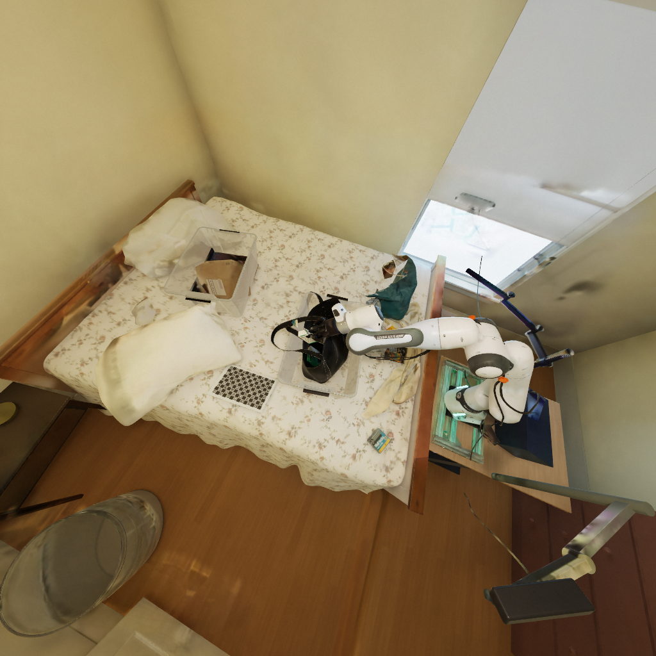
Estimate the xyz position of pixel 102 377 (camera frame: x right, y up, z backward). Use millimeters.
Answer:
(-1081, -238, -1024)

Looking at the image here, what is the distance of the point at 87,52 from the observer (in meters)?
1.07

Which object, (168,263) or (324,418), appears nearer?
(324,418)

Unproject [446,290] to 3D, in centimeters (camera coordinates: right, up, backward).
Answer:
(118.6, 37.4, -213.5)

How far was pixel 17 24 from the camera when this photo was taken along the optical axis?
87.9 cm

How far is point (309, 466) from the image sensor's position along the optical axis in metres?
1.22

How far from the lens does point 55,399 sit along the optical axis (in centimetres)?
126.0

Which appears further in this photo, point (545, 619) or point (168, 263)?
point (168, 263)

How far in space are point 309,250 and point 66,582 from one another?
251.0cm

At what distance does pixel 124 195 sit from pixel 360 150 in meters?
1.61

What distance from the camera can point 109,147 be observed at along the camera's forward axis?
1.28 meters

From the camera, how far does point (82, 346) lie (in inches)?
49.34

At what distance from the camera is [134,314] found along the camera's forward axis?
115.1cm

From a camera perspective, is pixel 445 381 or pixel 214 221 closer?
pixel 445 381

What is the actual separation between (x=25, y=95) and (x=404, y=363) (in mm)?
2256

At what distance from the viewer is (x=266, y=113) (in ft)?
4.85

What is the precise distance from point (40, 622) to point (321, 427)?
1.56m
